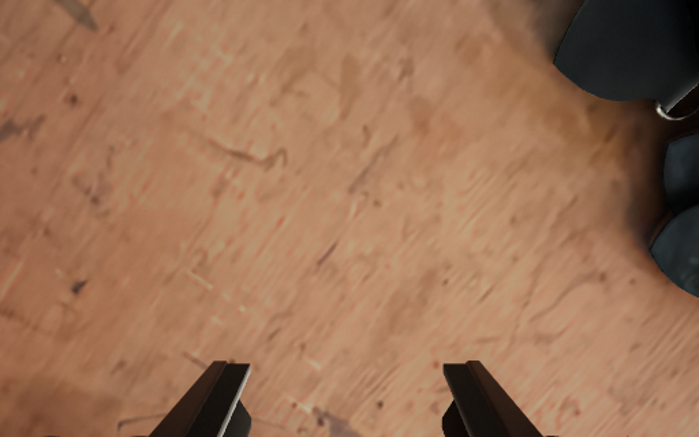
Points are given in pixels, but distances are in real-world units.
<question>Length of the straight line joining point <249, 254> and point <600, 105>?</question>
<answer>I get 0.140 metres.</answer>
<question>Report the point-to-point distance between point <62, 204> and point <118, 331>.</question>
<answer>About 0.051 metres, straight-line.</answer>
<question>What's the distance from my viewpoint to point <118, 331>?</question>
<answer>Estimated at 0.206 metres.</answer>
